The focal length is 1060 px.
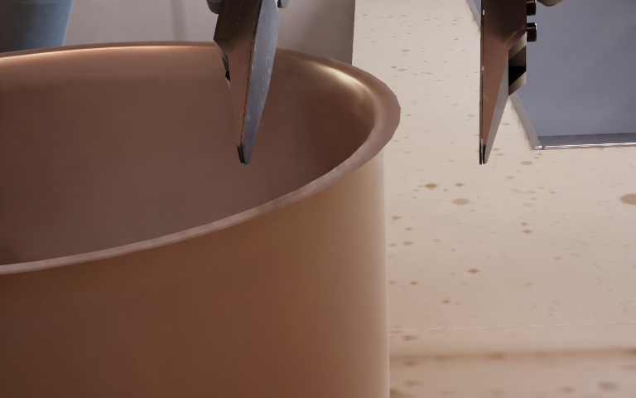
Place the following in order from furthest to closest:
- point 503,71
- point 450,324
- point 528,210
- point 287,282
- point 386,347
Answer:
point 528,210 → point 450,324 → point 386,347 → point 503,71 → point 287,282

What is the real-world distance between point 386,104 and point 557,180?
0.318 m

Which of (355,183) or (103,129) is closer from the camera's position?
(355,183)

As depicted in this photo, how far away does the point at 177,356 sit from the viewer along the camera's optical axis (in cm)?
23.5

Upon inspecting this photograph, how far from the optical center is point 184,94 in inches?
15.65

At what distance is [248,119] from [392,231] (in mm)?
276

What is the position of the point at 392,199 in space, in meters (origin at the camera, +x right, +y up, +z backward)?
(0.041, 0.000, -0.590)

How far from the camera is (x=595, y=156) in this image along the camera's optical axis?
0.637m

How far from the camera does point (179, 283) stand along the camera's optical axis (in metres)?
0.230

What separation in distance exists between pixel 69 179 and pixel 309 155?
10.1 centimetres

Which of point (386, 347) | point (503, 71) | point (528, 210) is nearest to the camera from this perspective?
point (503, 71)

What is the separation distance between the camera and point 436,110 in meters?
0.741

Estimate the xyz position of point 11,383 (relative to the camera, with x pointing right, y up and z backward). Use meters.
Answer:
(-0.065, -0.039, -0.225)

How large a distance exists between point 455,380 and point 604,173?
0.239m

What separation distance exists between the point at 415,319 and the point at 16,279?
0.265 m

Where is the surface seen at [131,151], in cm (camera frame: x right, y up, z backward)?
(-7.2, 1.8, -41.0)

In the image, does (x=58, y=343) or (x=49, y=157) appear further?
(x=49, y=157)

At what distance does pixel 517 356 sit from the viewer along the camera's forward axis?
425 mm

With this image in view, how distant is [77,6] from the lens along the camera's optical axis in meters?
1.517

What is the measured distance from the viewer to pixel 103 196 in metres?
0.416

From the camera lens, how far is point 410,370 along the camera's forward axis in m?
0.423

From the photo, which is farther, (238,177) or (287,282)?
(238,177)

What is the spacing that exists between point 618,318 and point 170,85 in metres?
0.211
